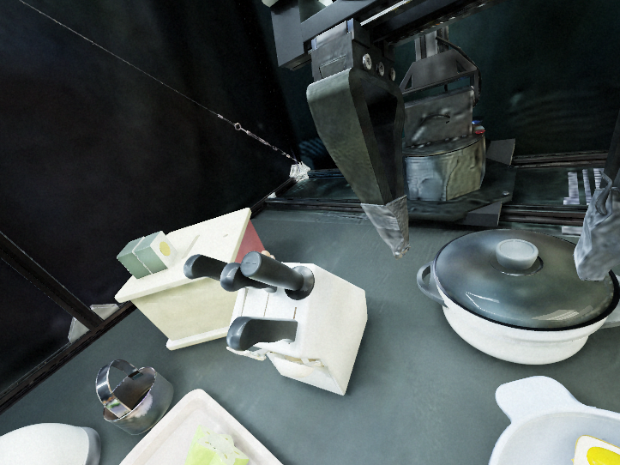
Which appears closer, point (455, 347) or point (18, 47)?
point (455, 347)

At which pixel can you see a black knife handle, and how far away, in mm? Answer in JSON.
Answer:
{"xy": [215, 269], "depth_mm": 177}

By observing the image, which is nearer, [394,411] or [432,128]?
[394,411]

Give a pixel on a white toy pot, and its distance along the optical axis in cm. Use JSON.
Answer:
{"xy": [512, 342], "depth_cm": 19.5}

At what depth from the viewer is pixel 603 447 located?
0.134 meters

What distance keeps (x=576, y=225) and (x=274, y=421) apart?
0.416 metres

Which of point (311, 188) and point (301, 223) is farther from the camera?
point (311, 188)

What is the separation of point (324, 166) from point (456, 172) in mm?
442

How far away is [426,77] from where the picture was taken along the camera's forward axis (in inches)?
13.62

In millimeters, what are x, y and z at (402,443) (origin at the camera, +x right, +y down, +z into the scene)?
(71, 163, 191)

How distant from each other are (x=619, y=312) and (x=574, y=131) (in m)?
0.416

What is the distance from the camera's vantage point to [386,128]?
0.384ft

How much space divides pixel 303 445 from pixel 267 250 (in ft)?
1.079

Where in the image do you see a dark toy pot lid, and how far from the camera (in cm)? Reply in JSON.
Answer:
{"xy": [537, 275], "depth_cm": 19.1}

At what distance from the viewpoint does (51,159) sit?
381 mm

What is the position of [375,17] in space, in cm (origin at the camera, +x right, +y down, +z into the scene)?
(2.2, -7.3, 8.6)

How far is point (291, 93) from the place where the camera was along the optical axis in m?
0.656

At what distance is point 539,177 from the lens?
0.418 metres

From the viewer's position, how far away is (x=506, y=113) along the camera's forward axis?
1.604ft

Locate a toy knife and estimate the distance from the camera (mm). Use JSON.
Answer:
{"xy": [238, 337], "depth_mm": 126}

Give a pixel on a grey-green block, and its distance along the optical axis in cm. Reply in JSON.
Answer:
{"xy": [147, 251], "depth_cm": 29.2}

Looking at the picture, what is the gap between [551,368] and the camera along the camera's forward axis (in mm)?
201
